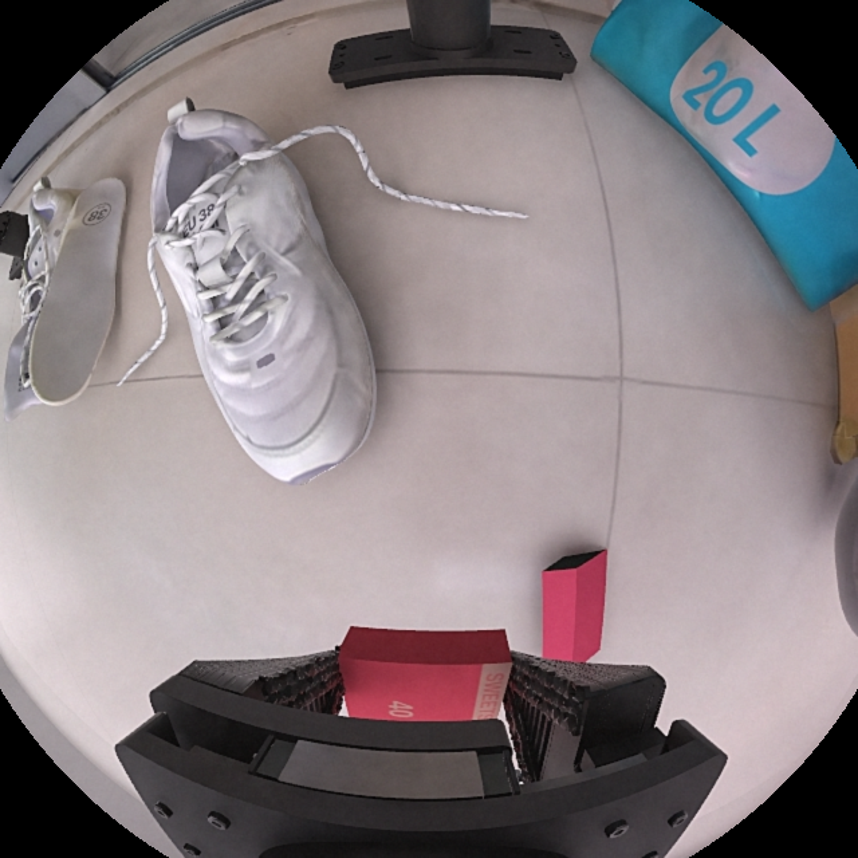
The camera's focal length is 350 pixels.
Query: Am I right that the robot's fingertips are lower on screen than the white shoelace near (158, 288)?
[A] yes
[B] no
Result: [A]
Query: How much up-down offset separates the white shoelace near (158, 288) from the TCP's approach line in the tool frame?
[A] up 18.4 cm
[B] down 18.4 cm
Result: [A]
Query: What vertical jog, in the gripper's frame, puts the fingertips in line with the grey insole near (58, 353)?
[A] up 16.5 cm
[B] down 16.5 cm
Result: [A]
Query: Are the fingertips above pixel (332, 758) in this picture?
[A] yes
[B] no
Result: [A]
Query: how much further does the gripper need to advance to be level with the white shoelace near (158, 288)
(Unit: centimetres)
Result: 1.1 cm
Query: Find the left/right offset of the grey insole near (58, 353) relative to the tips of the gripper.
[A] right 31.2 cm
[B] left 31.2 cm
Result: [B]
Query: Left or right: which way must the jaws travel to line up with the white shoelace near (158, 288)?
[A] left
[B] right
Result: [A]
